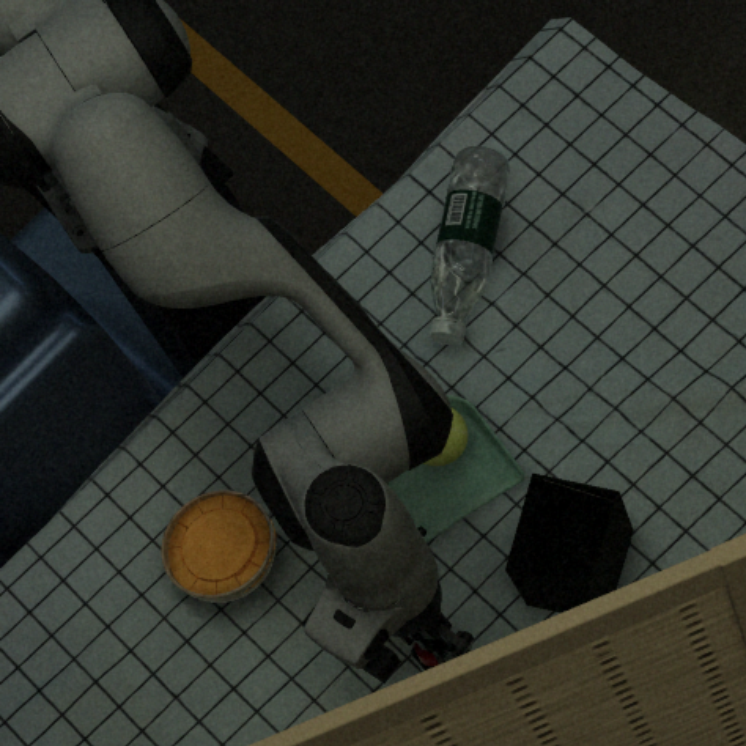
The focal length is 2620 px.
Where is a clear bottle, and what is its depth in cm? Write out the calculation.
Location: (477, 222)
Opposite edges: (451, 317), (485, 146)
Apparent span = √((485 − 451)² + (317 − 146)²) = 174 px
Real span ≈ 19.0 cm
Depth = focal length × real span / apparent span = 2620 × 19.0 / 174 = 286.1 cm
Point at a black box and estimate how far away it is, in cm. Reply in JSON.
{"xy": [589, 524], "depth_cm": 261.7}
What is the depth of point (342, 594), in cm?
231.7
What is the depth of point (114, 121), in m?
2.182
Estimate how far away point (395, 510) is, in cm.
221.9
